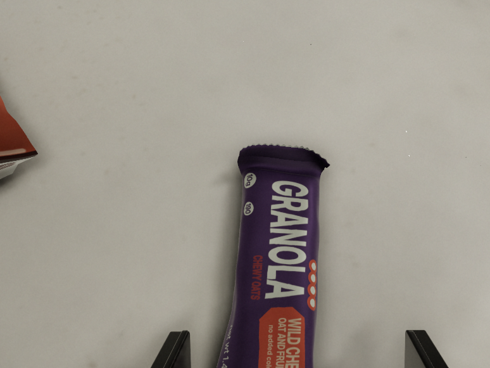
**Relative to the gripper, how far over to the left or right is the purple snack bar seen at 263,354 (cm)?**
1.4 centimeters to the left to line up with the purple snack bar seen at 263,354.

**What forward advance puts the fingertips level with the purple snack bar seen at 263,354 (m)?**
The purple snack bar seen at 263,354 is 0.005 meters ahead.

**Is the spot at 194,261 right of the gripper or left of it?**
I'm going with left.

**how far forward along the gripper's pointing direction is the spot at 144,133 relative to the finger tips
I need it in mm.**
81 millimeters.

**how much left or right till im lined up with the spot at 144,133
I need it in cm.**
Best guess: 8.4 centimeters to the left.

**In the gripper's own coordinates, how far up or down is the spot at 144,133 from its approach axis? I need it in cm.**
For the arm to point straight at the spot at 144,133, its up/down shift in gripper coordinates is 7.8 centimeters up.

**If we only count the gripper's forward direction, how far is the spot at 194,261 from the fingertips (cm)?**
Looks like 4.3 centimeters.

